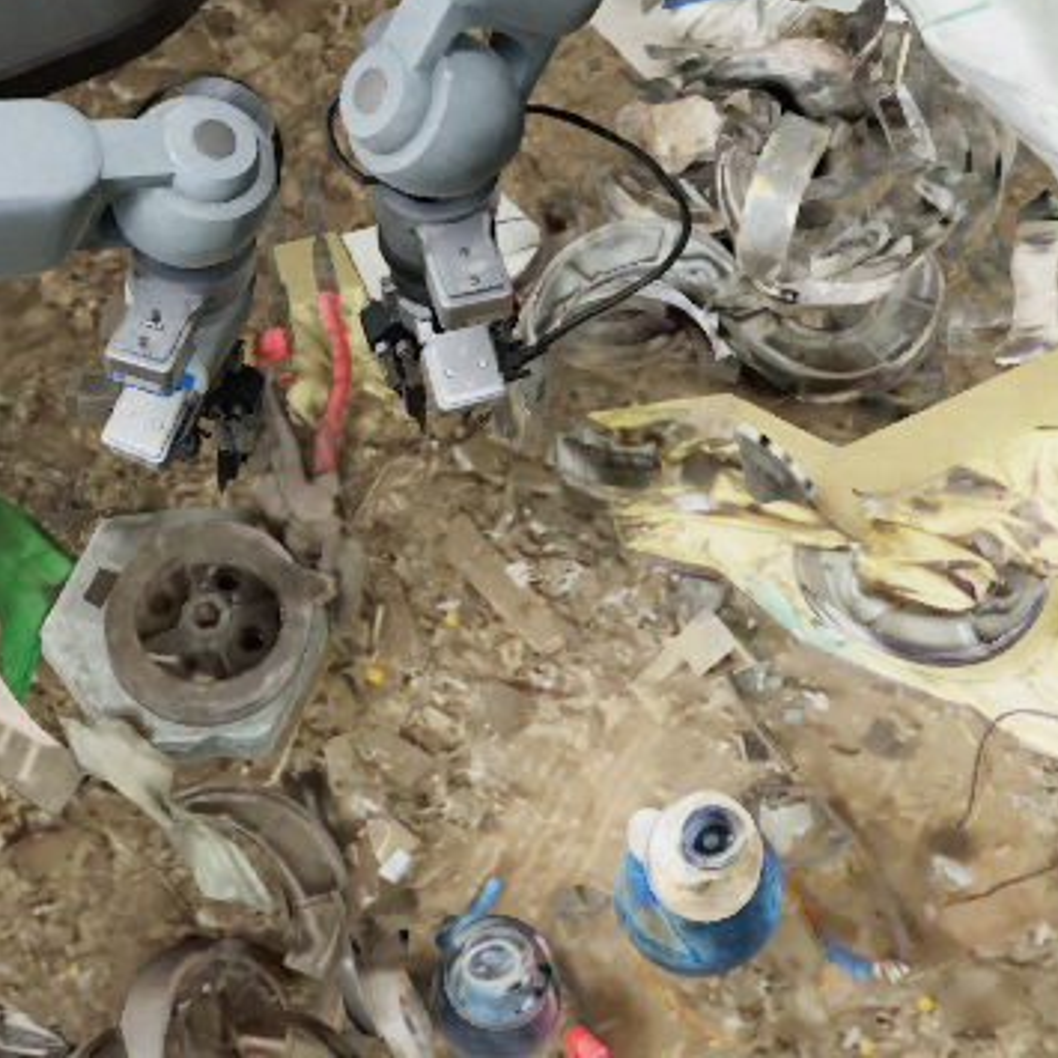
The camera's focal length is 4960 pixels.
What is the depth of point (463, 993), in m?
2.940
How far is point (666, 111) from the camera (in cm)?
324.7
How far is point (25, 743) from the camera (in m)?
3.091
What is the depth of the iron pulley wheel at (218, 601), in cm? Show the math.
True span ~ 13.6 cm
Edge pixels: (161, 717), (256, 527)
Span in the image = sqrt((256 - 161)**2 + (717 - 527)**2) = 212 px
Distance from the camera = focal length * true span / span in the image = 4960 * 13.6 / 212 = 318.2 cm
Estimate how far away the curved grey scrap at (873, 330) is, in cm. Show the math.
True span ~ 12.9 cm
Edge pixels: (752, 366), (941, 311)
Span in the image = sqrt((941 - 752)**2 + (366 - 311)**2) = 197 px
Distance from the camera = focal length * true span / span in the image = 4960 * 12.9 / 197 = 324.8 cm
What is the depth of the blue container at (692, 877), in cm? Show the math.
True span ~ 10.3 cm
Edge pixels: (613, 883), (783, 883)
Span in the image = 783 - 613 = 170 px
Distance from the camera = focal length * true span / span in the image = 4960 * 10.3 / 170 = 300.5 cm
